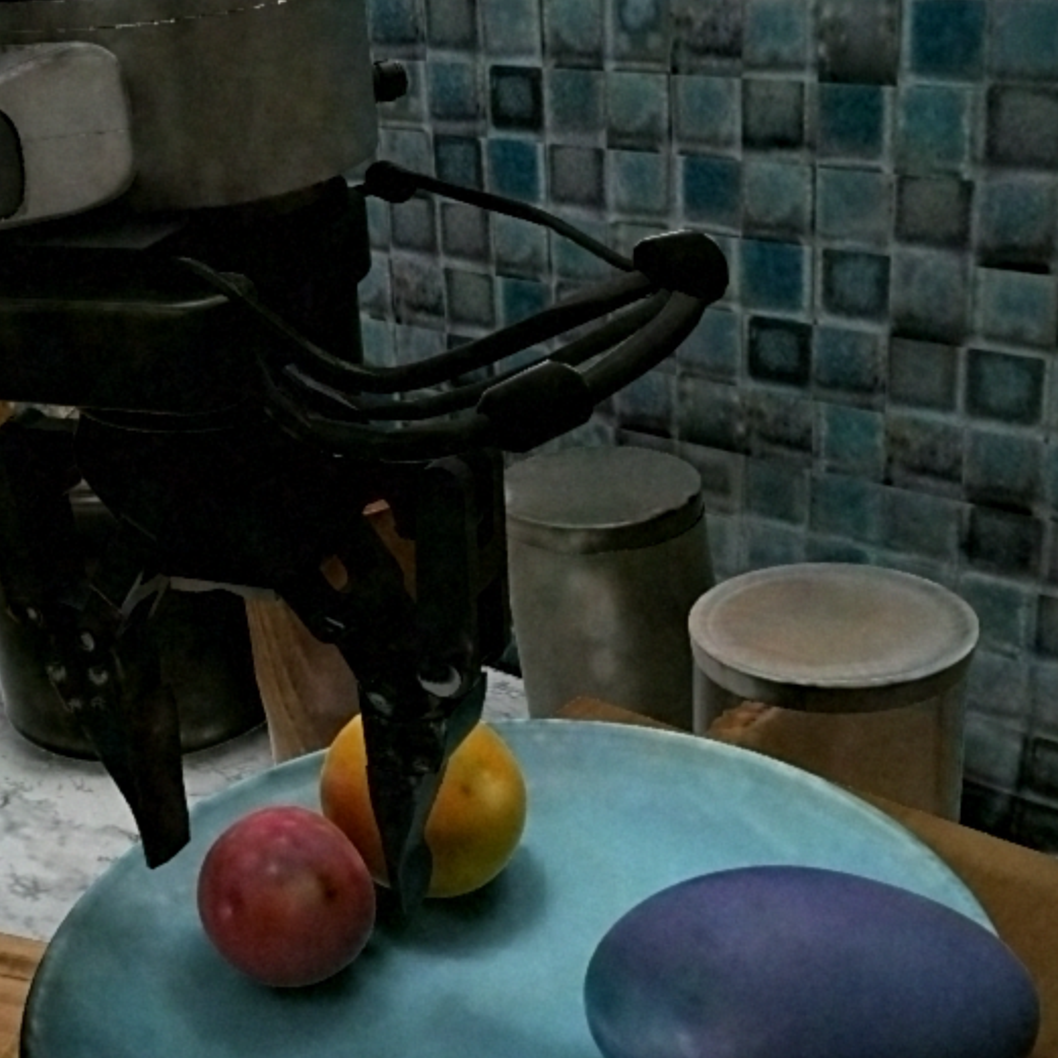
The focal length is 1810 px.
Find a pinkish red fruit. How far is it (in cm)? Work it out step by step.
Position in the image: (309, 918)
Edge pixels: (231, 826), (339, 970)
Apparent size = √((339 − 231)² + (970 − 826)²) = 180 px
Physical size ≈ 5.1 cm
Depth = focal length × physical size / apparent size = 1810 × 5.1 / 180 = 51.3 cm
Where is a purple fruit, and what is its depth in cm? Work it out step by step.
Position in the image: (813, 989)
Edge pixels: (585, 1007), (1039, 1007)
Apparent size = 1039 − 585 = 454 px
Physical size ≈ 10.4 cm
Depth = focal length × physical size / apparent size = 1810 × 10.4 / 454 = 41.5 cm
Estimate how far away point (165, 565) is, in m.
0.468
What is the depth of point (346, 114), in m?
0.398
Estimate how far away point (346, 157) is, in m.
0.401
